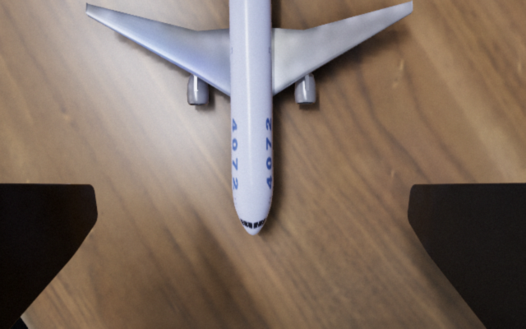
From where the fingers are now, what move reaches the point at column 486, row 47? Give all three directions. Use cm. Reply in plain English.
10.1 cm to the right, 4.1 cm up and 7.6 cm forward to reach the point at column 486, row 47.

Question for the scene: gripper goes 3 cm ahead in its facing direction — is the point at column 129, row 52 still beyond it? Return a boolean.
true

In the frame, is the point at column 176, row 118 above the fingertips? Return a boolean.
True.

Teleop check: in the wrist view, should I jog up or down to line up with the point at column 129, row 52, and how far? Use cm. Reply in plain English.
Approximately 3.9 cm up.

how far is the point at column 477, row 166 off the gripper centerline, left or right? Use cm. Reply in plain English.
Just about 9.8 cm to the right.

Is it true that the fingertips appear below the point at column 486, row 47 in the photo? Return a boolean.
True.

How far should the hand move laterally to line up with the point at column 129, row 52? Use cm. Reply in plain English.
Best guess: 5.5 cm to the left.

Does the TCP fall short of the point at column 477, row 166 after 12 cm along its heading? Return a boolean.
false

